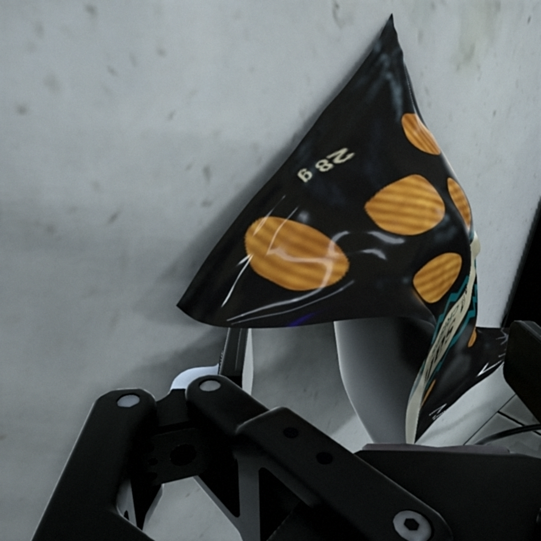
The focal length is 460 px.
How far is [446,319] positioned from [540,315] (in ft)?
0.80

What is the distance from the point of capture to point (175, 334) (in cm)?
14.6

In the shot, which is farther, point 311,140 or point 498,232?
point 498,232

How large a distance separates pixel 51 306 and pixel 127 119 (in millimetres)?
50

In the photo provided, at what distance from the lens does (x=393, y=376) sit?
0.14m

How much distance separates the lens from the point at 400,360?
5.53 inches

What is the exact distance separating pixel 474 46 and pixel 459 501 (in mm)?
202

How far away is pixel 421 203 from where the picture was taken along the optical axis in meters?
0.14

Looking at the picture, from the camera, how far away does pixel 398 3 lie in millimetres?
166

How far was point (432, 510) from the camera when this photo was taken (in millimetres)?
72

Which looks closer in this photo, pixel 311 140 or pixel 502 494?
pixel 502 494

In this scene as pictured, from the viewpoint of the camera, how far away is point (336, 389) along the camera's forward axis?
0.757 feet

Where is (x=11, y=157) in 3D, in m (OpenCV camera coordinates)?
(-0.055, -0.024, 0.098)

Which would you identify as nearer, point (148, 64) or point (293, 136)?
point (148, 64)

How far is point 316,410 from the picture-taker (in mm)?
224

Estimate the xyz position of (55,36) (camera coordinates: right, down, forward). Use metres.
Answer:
(-0.045, -0.048, 0.096)

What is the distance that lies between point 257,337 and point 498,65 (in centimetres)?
18.5
